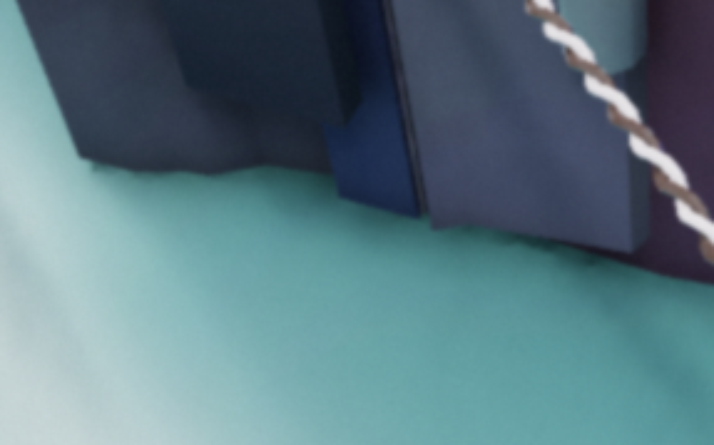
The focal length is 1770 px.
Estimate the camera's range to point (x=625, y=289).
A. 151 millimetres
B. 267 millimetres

B. 267 millimetres

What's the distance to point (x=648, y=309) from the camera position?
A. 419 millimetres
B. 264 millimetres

B. 264 millimetres

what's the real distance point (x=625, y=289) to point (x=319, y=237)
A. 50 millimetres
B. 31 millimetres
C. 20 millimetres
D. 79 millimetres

A. 50 millimetres

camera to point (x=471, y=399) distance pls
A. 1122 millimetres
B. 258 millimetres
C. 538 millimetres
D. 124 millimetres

B. 258 millimetres

